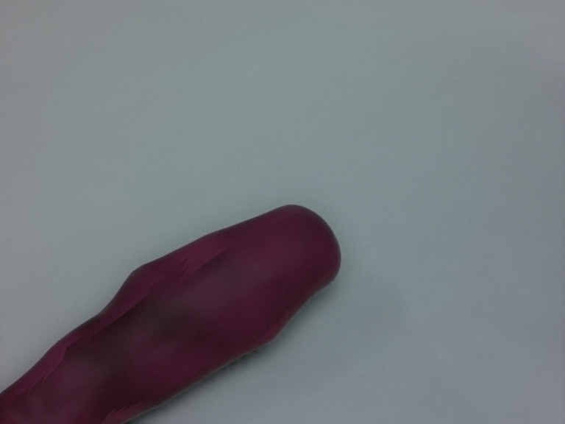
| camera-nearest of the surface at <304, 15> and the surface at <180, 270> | the surface at <180, 270> |
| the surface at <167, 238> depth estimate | 395 mm |
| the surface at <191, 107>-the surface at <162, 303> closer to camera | the surface at <162, 303> |
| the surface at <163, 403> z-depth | 362 mm |
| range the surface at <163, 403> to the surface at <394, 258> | 84 mm |
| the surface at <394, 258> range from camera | 395 mm |
